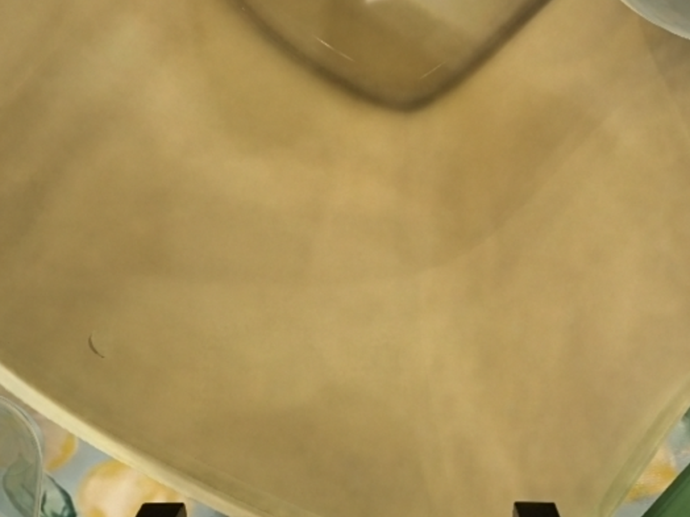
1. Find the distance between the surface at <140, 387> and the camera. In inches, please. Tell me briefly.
Looking through the camera, the surface at <140, 387> is about 8.8 inches away.
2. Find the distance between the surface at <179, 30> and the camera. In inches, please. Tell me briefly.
Looking through the camera, the surface at <179, 30> is about 13.3 inches away.
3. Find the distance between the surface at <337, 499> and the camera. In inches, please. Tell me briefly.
Looking through the camera, the surface at <337, 499> is about 8.7 inches away.
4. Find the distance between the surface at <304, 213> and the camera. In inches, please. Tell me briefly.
Looking through the camera, the surface at <304, 213> is about 12.3 inches away.
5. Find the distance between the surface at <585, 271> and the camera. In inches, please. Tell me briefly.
Looking through the camera, the surface at <585, 271> is about 9.4 inches away.
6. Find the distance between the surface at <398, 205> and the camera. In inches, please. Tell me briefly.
Looking through the camera, the surface at <398, 205> is about 13.0 inches away.
